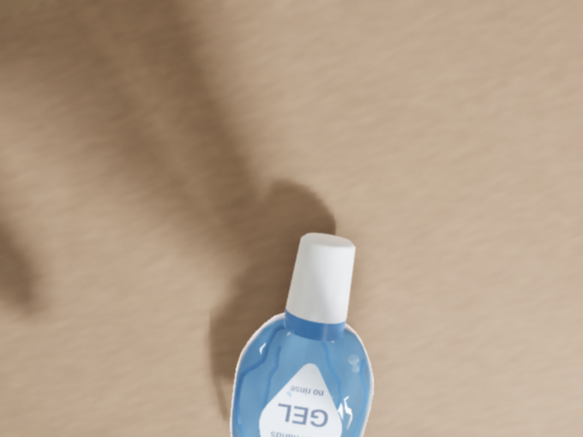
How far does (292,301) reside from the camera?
0.14 m

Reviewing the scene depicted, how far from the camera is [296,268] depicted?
0.14 meters

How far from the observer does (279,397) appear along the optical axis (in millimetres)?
140

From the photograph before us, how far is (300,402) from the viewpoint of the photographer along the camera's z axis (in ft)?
0.46

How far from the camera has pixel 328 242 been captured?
0.14m

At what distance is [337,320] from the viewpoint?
140 millimetres

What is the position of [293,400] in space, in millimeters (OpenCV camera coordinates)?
(0, 39, 140)

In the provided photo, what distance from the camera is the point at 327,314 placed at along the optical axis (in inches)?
5.46

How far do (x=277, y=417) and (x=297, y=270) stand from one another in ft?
0.10

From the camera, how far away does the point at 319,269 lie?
0.451ft

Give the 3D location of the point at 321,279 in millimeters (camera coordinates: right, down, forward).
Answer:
(6, 13, 138)

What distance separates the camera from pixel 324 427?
141mm

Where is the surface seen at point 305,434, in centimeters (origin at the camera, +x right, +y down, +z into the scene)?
(0.3, 4.6, 14.1)
